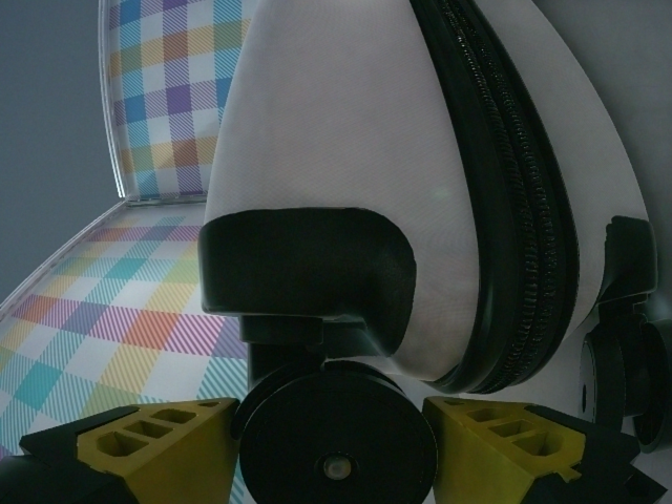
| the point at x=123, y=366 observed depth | 36 cm |
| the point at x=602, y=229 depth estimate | 8 cm |
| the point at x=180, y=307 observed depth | 49 cm |
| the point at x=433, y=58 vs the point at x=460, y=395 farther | the point at x=460, y=395 |
